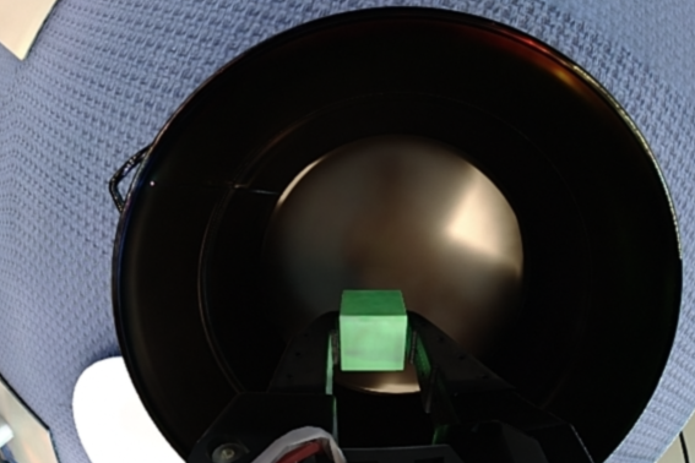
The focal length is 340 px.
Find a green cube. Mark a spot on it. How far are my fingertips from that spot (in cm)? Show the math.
Where the fingertips would meet: pixel (360, 317), depth: about 12.0 cm
Green cube: pixel (384, 315), depth: about 9.9 cm
Forward = object depth - fingertip depth = 9.9 - 12.0 = -2.1 cm
Right of the fingertips: about 0.7 cm
Down from the fingertips: about -0.4 cm
Total distance = sqrt(forward^2 + right^2 + down^2) = sqrt((-2.1)^2 + 0.7^2 + (-0.4)^2) = 2.2 cm
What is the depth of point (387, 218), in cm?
15.0
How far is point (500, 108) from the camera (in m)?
0.088
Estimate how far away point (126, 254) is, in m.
0.078
